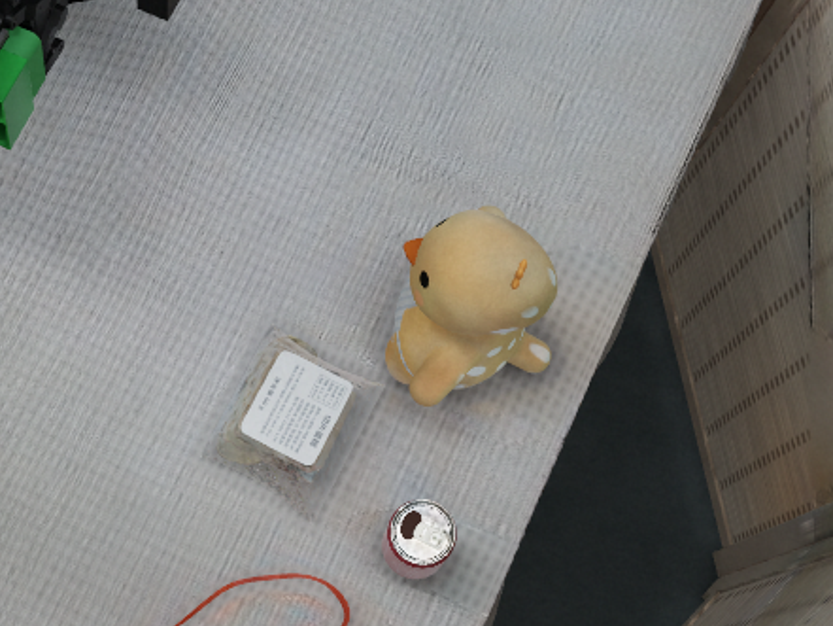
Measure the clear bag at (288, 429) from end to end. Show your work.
Actual size ~ 11.0 cm
Edge pixels: (260, 482), (326, 361)
Size in the image = sqrt((326 - 260)**2 + (482 - 361)**2) = 138 px
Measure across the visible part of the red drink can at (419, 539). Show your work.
Actual size ~ 5.0 cm
Edge pixels: (388, 524), (449, 554)
Size in the image = sqrt((449 - 388)**2 + (554 - 524)**2) = 68 px
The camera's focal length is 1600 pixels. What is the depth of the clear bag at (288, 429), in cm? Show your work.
Depth = focal length * actual size / size in the image = 1600 * 11.0 / 138 = 127.5 cm
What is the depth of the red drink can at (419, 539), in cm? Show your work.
Depth = focal length * actual size / size in the image = 1600 * 5.0 / 68 = 117.6 cm
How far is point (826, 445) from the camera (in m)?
1.576
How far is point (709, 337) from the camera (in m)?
1.885
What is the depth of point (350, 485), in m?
1.281
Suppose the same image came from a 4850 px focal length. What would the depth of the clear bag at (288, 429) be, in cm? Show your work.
Depth = focal length * actual size / size in the image = 4850 * 11.0 / 138 = 386.6 cm
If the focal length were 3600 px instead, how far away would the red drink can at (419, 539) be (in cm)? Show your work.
Depth = focal length * actual size / size in the image = 3600 * 5.0 / 68 = 264.7 cm
